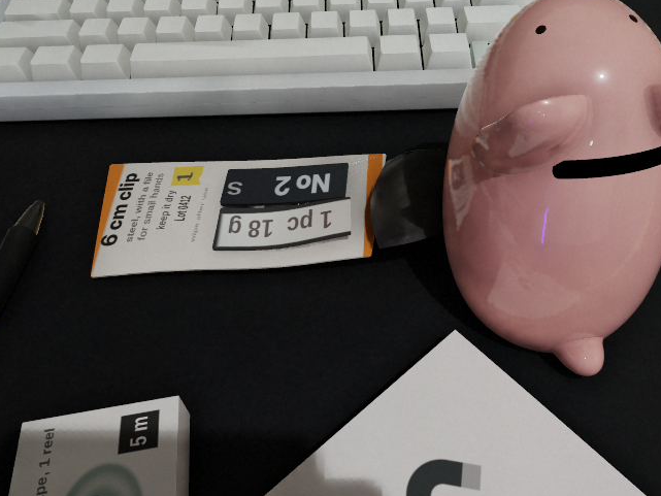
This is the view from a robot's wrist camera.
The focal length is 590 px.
The camera sees pixel 184,209 at a depth of 25 cm.
The pink piggy bank @ 560,185 and pixel 277,156 sit about 15 cm from each other.
Pixel 238,154 has a depth from the camera of 28 cm.
Pixel 325,469 has a depth from the camera of 18 cm.
Pixel 568,302 sits 18 cm from the camera.
The pink piggy bank @ 560,185 lies at roughly 16 cm from the camera.
